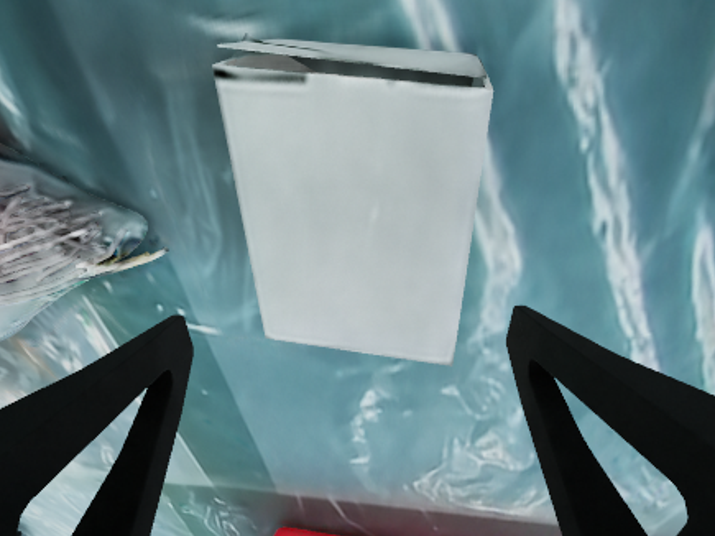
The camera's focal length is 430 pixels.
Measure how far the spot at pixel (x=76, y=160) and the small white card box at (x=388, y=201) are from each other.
around 183 millimeters
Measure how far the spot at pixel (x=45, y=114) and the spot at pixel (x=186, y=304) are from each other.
around 127 millimeters
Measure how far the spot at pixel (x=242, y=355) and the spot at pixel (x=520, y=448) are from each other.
around 195 millimeters
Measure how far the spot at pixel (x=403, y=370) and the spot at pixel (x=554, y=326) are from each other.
around 177 millimeters
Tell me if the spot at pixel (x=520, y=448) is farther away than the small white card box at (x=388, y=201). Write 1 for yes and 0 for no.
1
